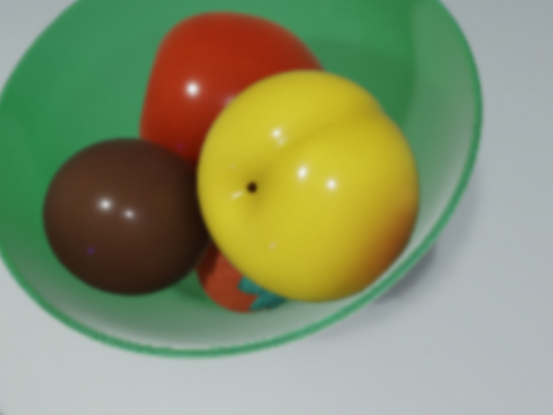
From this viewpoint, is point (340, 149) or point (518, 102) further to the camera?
point (518, 102)

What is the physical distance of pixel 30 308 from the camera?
19.9cm

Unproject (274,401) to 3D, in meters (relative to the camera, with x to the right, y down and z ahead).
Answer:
(-0.003, 0.070, 0.175)

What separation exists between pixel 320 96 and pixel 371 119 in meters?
0.013

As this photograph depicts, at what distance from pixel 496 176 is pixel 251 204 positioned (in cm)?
13.4

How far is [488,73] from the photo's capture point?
0.225 meters

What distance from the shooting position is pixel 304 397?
0.572ft

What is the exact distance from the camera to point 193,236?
133mm

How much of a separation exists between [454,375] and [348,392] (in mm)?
37

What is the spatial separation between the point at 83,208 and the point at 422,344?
0.130m

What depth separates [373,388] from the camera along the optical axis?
0.569ft

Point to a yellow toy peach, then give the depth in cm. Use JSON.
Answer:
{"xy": [323, 161], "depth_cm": 10.0}

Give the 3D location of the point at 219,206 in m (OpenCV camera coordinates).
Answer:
(-0.016, -0.001, 0.115)

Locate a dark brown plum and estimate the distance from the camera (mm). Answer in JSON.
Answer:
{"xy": [104, 193], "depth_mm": 120}

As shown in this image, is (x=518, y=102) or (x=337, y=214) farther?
(x=518, y=102)

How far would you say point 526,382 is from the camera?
0.559 feet

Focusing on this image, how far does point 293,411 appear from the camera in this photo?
0.173 m

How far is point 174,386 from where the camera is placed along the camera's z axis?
180 mm
